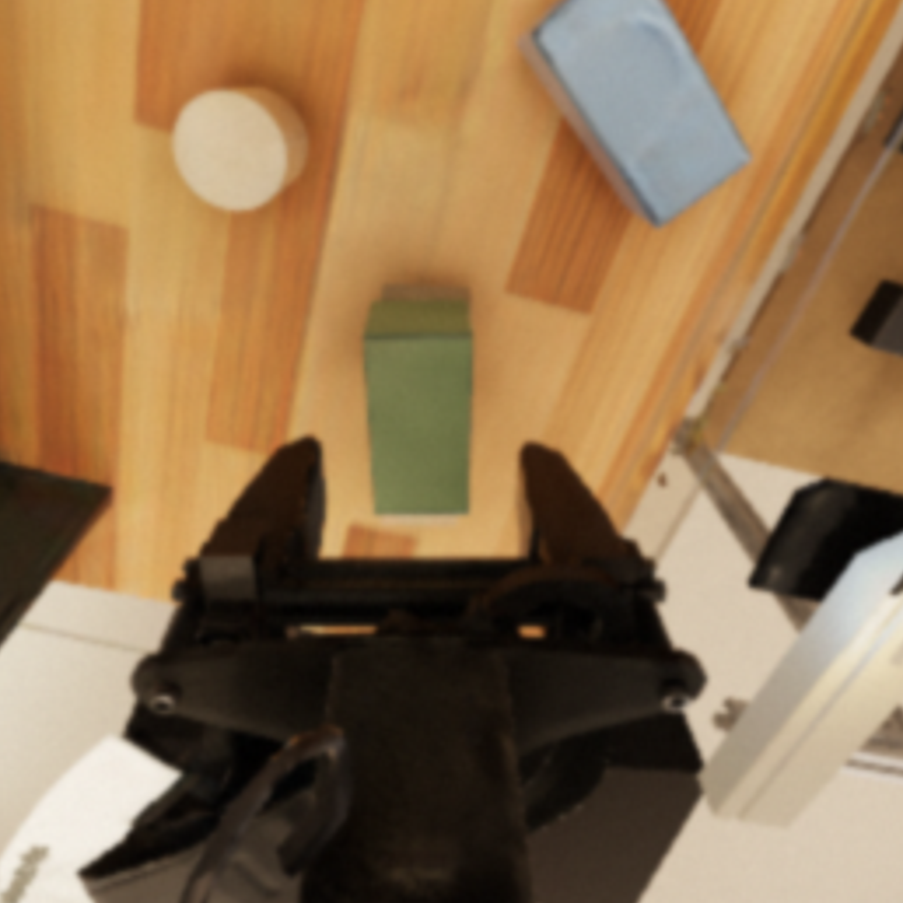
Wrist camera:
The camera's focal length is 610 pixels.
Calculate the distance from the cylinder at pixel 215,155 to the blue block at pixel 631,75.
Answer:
10.4 centimeters
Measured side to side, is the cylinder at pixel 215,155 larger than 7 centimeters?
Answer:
Nope
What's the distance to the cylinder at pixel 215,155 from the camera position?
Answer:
15.4 centimeters
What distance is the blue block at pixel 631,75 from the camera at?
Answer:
14.5 centimeters
